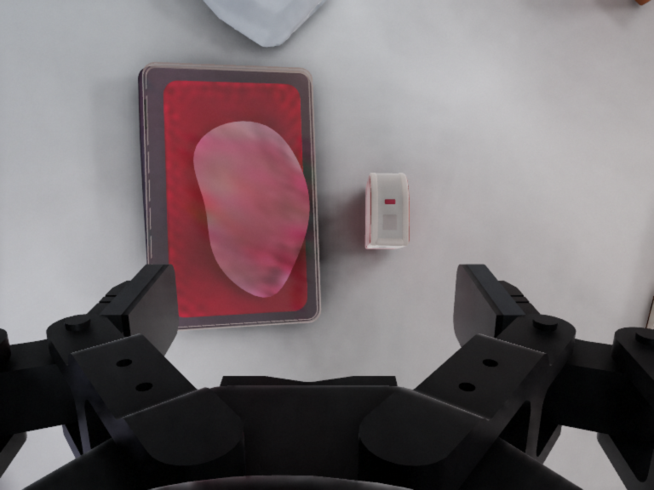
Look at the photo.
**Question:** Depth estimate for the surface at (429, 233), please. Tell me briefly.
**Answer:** About 11.7 inches.

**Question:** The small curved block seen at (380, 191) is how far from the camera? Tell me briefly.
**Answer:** Depth: 8.9 inches.

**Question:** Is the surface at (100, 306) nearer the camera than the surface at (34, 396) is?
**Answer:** No

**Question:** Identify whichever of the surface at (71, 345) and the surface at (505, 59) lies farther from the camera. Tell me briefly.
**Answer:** I think the surface at (505, 59).

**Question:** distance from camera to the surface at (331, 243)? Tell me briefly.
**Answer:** Maybe 11.3 inches.

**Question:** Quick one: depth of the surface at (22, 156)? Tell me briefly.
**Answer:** Depth: 10.1 inches.

